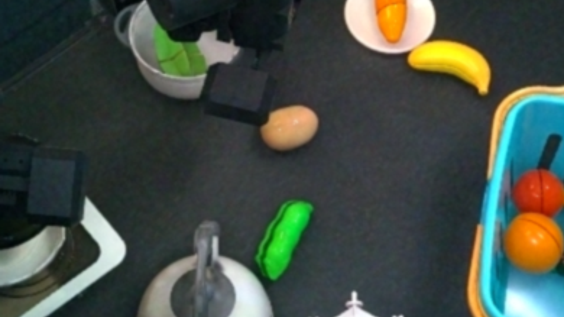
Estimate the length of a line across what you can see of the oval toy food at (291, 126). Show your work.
Real size: about 6.0 cm
Opposite edges: (261, 137), (318, 118)
Apparent size = sqrt((318 - 261)^2 + (137 - 118)^2) = 60 px
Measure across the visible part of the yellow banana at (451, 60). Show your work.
Real size: about 8.3 cm
Opposite edges: (417, 47), (490, 76)
Apparent size = sqrt((490 - 417)^2 + (76 - 47)^2) = 79 px
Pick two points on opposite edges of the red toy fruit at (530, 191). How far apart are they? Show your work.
Real size: about 3.2 cm
Opposite edges: (511, 191), (542, 191)
Apparent size = 542 - 511 = 31 px
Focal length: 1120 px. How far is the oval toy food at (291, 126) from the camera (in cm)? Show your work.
Distance = focal length * real size / apparent size = 1120 * 6.0 / 60 = 112.0 cm
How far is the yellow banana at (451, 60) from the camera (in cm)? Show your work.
Distance = focal length * real size / apparent size = 1120 * 8.3 / 79 = 117.7 cm
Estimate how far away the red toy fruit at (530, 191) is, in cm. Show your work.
Distance = focal length * real size / apparent size = 1120 * 3.2 / 31 = 115.6 cm
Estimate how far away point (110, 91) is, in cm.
115.5
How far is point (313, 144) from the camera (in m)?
1.147
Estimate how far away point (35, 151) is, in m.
0.879
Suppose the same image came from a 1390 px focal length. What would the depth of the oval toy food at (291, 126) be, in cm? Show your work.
Distance = focal length * real size / apparent size = 1390 * 6.0 / 60 = 139.0 cm
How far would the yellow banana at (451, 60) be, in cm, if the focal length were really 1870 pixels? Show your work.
Distance = focal length * real size / apparent size = 1870 * 8.3 / 79 = 196.5 cm
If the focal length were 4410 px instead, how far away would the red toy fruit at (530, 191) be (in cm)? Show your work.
Distance = focal length * real size / apparent size = 4410 * 3.2 / 31 = 455.2 cm
